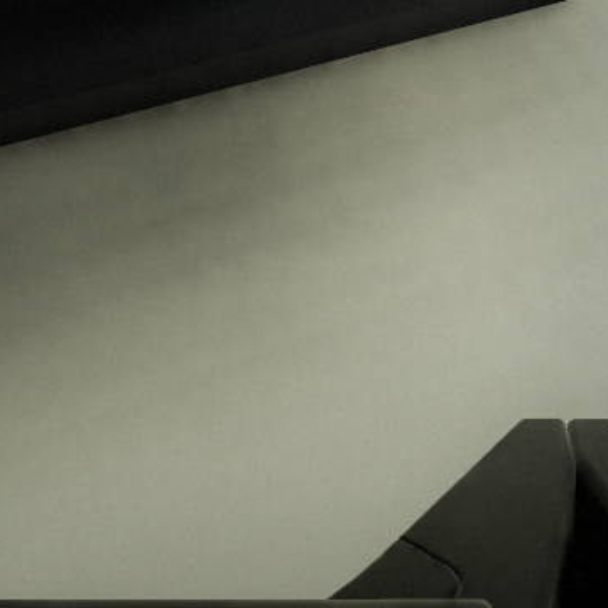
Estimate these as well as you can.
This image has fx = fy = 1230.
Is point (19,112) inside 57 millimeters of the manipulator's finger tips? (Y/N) N
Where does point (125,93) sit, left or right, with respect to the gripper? Left
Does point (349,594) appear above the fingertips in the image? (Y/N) N
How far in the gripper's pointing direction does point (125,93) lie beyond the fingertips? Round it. Approximately 7 centimeters
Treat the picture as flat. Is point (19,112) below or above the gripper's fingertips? Above
